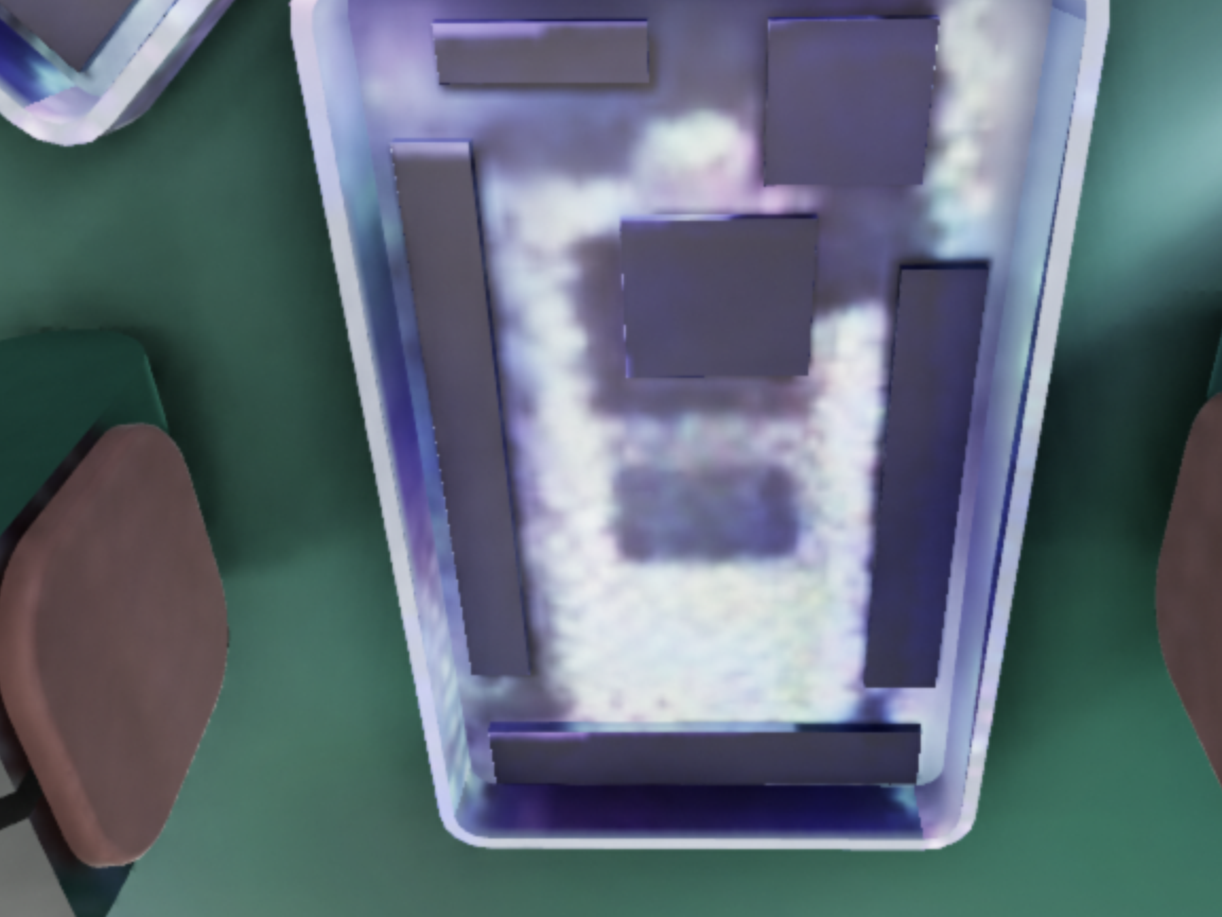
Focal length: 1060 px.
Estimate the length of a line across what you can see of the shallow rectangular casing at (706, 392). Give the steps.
True span: about 6.6 cm
Opposite edges: (359, 392), (1048, 392)
Span in pixels = 1048 - 359 = 689 px
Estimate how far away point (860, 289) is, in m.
0.103
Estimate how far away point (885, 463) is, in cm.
11.0
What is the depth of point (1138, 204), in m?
0.100
